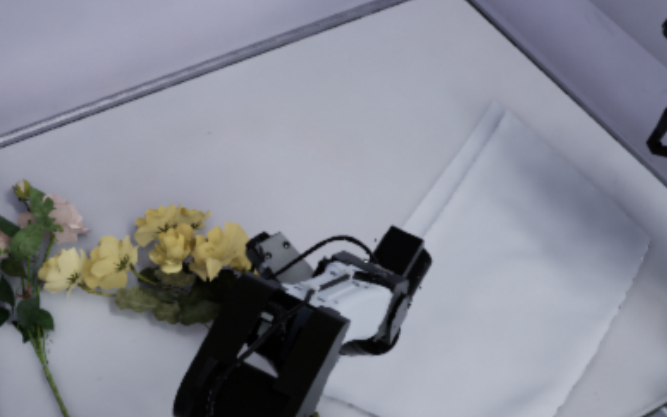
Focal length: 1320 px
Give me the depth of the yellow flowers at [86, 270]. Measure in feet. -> ~4.9 feet.
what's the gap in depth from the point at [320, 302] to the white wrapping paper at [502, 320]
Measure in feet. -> ~1.6 feet.
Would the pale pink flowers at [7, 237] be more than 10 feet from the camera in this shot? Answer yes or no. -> No.
